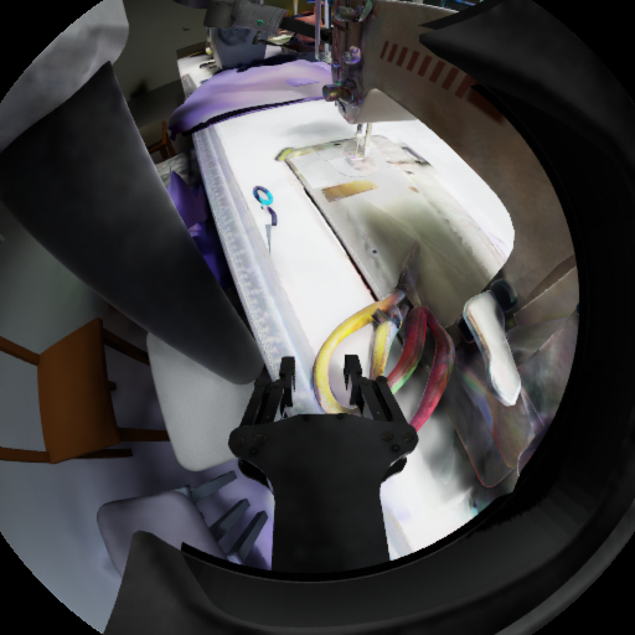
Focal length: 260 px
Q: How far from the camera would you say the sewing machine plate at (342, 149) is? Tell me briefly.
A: In this image, the depth of the sewing machine plate at (342, 149) is roughly 33.0 centimetres.
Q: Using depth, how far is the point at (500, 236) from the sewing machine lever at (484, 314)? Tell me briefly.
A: Between the point at (500, 236) and the sewing machine lever at (484, 314), the distance is 24.0 centimetres.
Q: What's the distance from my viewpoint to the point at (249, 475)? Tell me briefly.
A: The point at (249, 475) sits 11.4 centimetres from the camera.
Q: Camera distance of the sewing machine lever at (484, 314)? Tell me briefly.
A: The sewing machine lever at (484, 314) is at a depth of 11.7 centimetres.
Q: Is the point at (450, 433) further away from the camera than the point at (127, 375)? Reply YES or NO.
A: NO.
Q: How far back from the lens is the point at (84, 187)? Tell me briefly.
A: The camera sees the point at (84, 187) at a depth of 11.1 centimetres.
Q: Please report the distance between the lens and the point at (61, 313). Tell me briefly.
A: Seen from the camera, the point at (61, 313) lies at a depth of 103.0 centimetres.
